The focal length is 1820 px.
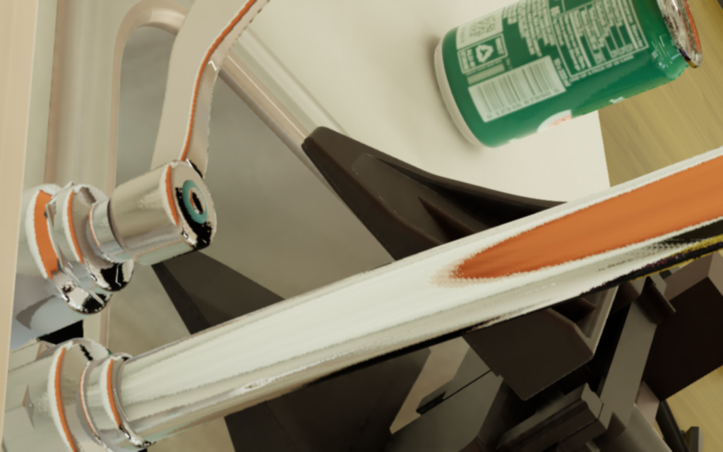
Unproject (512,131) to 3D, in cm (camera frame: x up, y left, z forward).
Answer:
(4.1, -6.6, 79.3)

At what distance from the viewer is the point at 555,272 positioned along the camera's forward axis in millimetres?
322

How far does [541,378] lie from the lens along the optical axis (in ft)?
1.358

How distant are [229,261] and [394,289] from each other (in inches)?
13.97

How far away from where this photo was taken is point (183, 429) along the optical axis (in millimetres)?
358

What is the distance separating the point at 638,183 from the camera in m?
0.319

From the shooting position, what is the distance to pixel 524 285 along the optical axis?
32.4 centimetres

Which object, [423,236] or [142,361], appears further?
[423,236]

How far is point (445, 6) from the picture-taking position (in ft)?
2.765

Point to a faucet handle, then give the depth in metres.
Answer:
(156, 202), 0.389 metres

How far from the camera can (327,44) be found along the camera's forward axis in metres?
0.691

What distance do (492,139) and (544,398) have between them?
0.333 meters

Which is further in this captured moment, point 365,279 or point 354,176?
point 354,176

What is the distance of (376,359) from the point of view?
340mm

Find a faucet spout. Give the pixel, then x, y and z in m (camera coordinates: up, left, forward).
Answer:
(437,294), at (-0.012, -0.014, 0.330)

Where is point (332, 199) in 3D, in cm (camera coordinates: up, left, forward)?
(1.0, 1.1, 66.1)

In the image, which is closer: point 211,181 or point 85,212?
point 85,212

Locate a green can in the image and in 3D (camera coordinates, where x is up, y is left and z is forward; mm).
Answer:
(582, 69), at (66, -93, 767)

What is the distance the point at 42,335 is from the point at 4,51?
0.138 metres

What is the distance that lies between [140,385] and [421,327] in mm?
60
